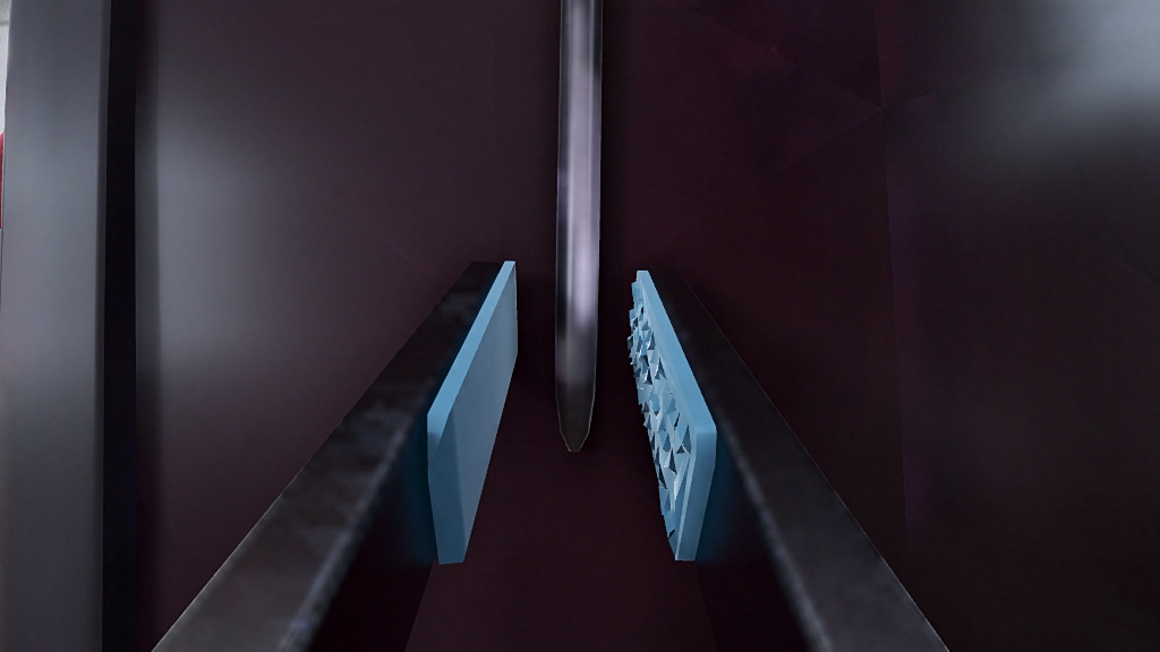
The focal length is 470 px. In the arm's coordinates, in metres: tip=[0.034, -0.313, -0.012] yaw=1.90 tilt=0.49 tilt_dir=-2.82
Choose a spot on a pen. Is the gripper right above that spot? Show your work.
Pen: pixel (585, 22)
Spot straight below the gripper: (572, 312)
Error right in the image ≈ 0.001 m
Error up in the image ≈ 0.059 m
Image right, in the arm's axes = (cos(yaw), sin(yaw)) = (cos(1.90), sin(1.90)) = (-0.323, 0.946)
Image up, in the arm's axes = (-sin(yaw), cos(yaw)) = (-0.946, -0.323)
Move = error right × image right + error up × image up = 0.001 × (-0.323, 0.946) + 0.059 × (-0.946, -0.323) = (-0.056, -0.018) m
Target = tip + move = (0.034, -0.313) + (-0.056, -0.018) = (-0.022, -0.331) m
Length of the move = √((-0.056)² + (-0.018)²) = 0.059 m
Lined up (within 0.02 m)? 0.059 ≥ 0.02, so no
